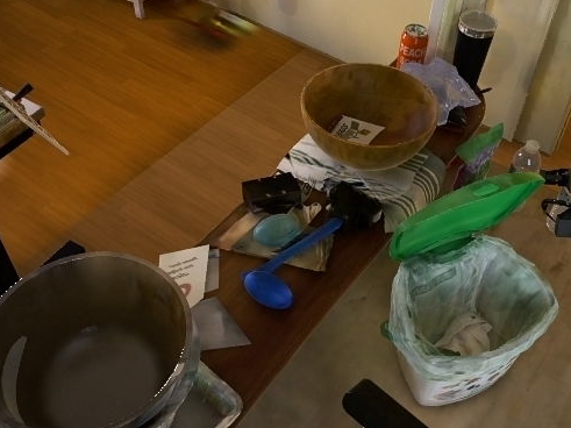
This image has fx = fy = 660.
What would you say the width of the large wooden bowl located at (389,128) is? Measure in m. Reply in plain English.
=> 0.28m, roughly.
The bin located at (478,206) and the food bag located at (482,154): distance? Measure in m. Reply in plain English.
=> It comes to 0.35m.
